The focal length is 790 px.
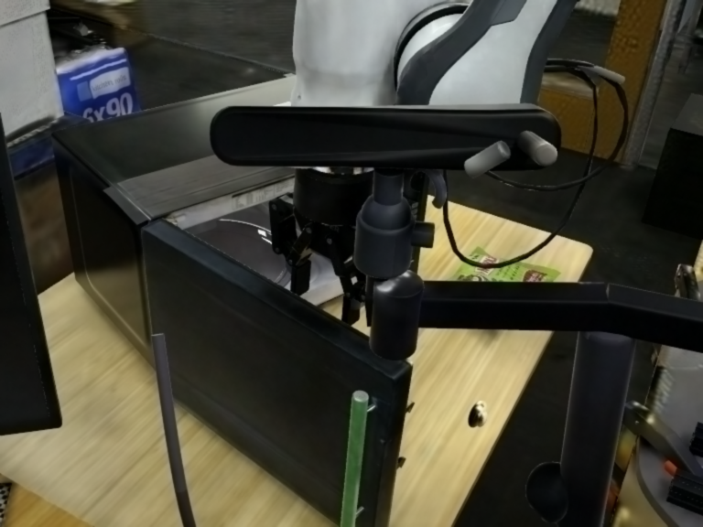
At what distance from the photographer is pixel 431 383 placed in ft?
3.50

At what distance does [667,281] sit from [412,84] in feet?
7.13

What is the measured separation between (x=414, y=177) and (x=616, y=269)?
5.318ft

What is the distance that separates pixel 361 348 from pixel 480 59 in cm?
29.8

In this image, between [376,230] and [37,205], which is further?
[37,205]

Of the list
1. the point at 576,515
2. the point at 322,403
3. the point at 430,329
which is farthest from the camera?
the point at 430,329

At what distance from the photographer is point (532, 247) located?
1.37 meters

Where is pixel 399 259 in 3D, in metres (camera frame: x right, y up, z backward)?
(0.025, 0.002, -0.415)

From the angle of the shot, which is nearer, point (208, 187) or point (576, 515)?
point (576, 515)

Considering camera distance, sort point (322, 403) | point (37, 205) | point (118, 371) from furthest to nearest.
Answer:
point (37, 205), point (118, 371), point (322, 403)

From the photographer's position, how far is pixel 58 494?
0.88 metres

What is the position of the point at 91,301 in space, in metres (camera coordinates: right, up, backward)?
(-0.386, -0.056, -1.165)

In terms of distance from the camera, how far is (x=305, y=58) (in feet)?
2.06

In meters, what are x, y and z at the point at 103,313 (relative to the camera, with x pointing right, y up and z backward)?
(-0.360, -0.073, -1.144)

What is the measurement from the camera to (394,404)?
72.0 centimetres

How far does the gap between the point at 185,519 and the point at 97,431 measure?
28.26 inches

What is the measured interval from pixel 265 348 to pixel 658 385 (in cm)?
40.9

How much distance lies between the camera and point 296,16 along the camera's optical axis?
2.065 ft

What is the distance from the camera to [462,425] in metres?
1.01

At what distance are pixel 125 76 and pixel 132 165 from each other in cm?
90.7

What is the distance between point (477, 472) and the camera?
3.100ft

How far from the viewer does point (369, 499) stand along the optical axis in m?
0.80

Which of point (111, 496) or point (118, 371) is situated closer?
point (111, 496)
